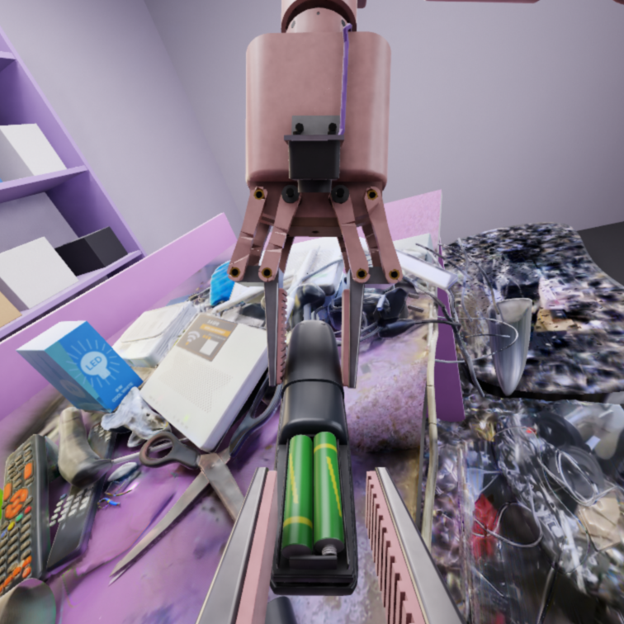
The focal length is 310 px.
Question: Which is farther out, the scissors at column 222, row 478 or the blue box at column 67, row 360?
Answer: the blue box

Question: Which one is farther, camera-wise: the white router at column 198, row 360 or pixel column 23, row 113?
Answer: pixel column 23, row 113

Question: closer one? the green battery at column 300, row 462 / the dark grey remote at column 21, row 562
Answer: the green battery

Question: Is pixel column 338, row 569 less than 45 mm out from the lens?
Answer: nope

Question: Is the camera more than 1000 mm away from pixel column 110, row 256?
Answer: yep

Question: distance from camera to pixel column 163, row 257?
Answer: 934 mm

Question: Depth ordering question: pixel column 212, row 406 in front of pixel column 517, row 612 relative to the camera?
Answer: yep

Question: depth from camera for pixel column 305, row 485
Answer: 116 mm

